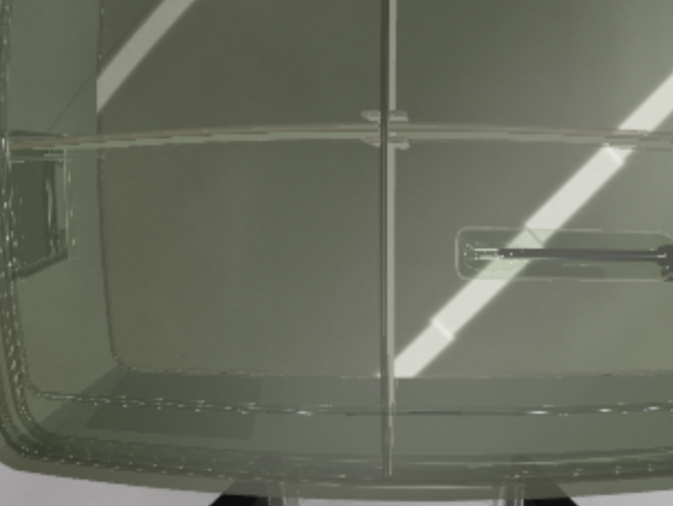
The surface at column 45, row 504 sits 18.5 cm from the camera.
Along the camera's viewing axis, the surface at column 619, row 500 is 16.0 cm out.
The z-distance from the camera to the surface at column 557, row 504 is 7.9 cm.
